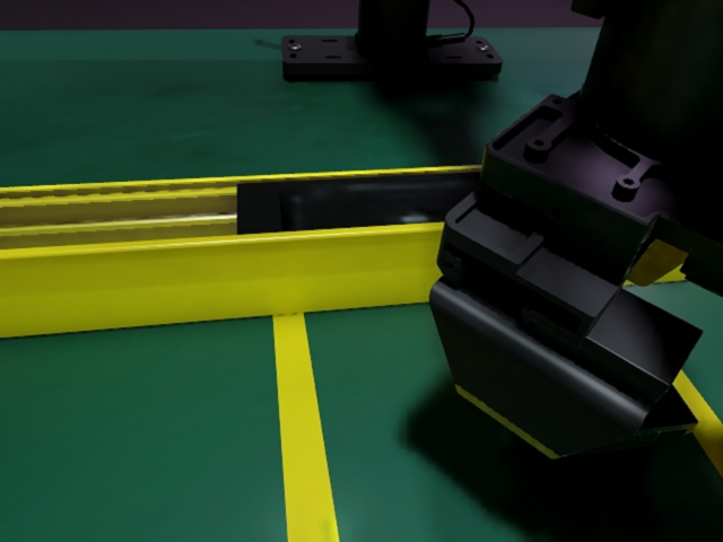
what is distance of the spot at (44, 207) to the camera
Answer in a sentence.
Measured from the camera, the spot at (44, 207) is 0.283 m away.

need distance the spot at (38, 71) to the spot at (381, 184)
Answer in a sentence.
The spot at (38, 71) and the spot at (381, 184) are 0.377 m apart.

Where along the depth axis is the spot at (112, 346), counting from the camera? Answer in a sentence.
From the lens, the spot at (112, 346) is about 0.266 m away.

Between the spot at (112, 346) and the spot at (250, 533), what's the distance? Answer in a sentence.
The real-world distance between the spot at (112, 346) and the spot at (250, 533) is approximately 0.115 m.

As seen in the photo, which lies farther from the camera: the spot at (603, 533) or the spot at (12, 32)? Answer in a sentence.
Of the spot at (603, 533) and the spot at (12, 32), the camera is farther from the spot at (12, 32).

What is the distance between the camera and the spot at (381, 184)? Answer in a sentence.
Seen from the camera, the spot at (381, 184) lies at a depth of 0.293 m.

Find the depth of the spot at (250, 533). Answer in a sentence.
In this image, the depth of the spot at (250, 533) is roughly 0.204 m.

